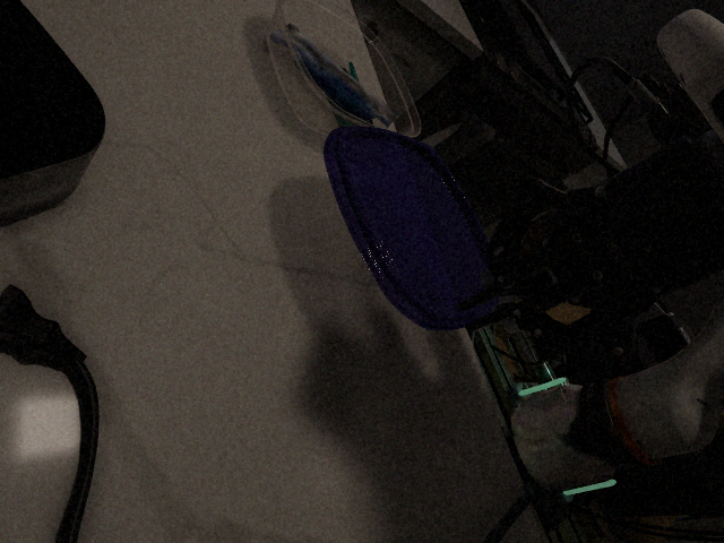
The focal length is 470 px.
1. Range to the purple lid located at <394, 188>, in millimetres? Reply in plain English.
The depth of the purple lid located at <394, 188> is 370 mm.
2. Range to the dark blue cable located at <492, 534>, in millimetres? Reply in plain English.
The depth of the dark blue cable located at <492, 534> is 309 mm.
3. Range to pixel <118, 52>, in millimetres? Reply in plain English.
The depth of pixel <118, 52> is 332 mm.
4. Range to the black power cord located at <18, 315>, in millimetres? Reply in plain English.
The depth of the black power cord located at <18, 315> is 201 mm.
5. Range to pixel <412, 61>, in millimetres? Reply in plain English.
The depth of pixel <412, 61> is 1115 mm.
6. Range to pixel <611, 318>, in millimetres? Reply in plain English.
The depth of pixel <611, 318> is 796 mm.
